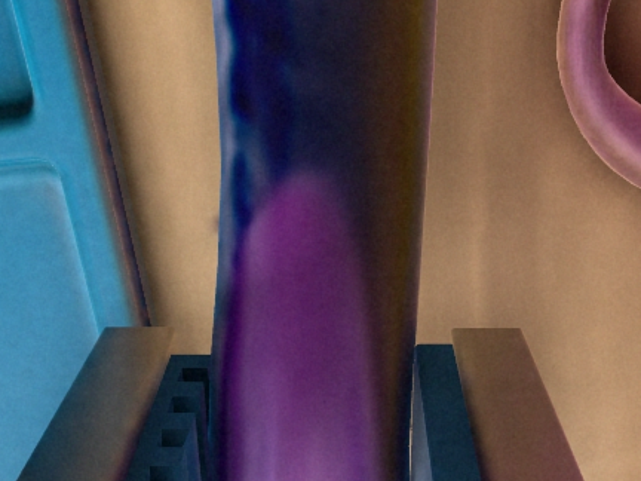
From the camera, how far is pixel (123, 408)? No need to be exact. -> 6 cm
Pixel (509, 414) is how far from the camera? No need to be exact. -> 6 cm
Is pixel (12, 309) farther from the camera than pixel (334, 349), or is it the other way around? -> pixel (12, 309)
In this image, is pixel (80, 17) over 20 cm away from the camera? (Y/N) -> N
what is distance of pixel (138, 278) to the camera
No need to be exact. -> 9 cm
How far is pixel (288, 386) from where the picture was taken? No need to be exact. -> 6 cm
